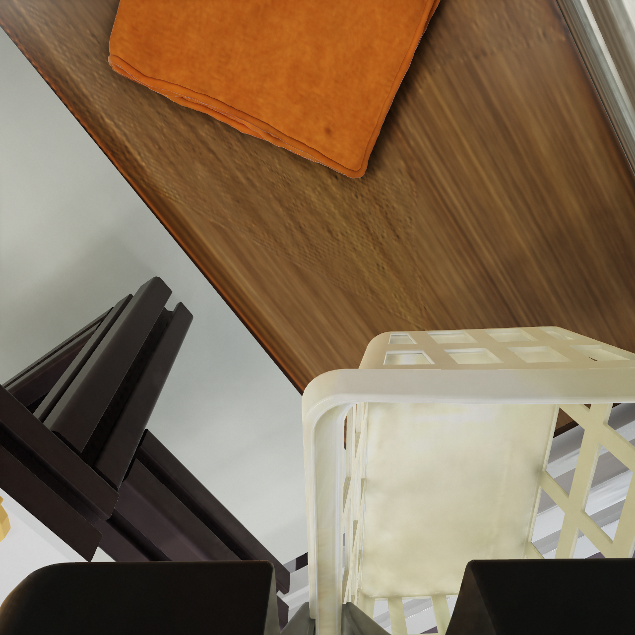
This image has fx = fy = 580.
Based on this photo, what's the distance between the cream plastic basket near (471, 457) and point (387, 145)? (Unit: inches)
Roughly 4.9 inches.
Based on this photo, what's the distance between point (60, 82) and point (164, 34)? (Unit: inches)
Roughly 1.9 inches.
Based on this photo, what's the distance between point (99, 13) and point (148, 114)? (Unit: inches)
Roughly 1.5 inches.
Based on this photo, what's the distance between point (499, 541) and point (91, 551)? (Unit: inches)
Roughly 5.9 inches.
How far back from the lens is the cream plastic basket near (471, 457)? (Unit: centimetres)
Roughly 19.0 centimetres.
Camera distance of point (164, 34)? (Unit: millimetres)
Roughly 204 millimetres.
